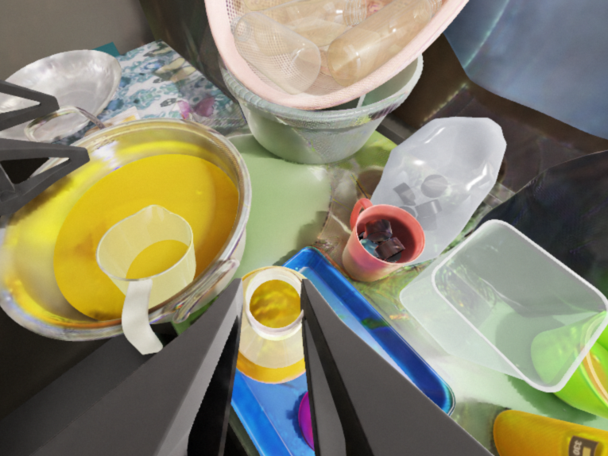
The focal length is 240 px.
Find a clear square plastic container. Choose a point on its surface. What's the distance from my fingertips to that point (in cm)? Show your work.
Where the fingertips would meet: pixel (271, 291), depth ≈ 10.7 cm
Clear square plastic container: pixel (503, 300), depth ≈ 31.6 cm
Forward = object depth − fingertip depth = 31.6 − 10.7 = 20.9 cm
Right of the fingertips ≈ 29.9 cm
Down from the fingertips ≈ 8.1 cm
Total distance = √(forward² + right² + down²) = √(20.9² + 29.9² + 8.1²) = 37.4 cm
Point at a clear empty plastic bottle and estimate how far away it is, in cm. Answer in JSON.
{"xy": [272, 59], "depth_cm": 29.7}
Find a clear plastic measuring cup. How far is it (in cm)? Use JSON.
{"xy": [119, 242], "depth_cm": 27.1}
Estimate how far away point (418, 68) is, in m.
0.352
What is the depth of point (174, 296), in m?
0.221
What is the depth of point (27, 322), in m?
0.212
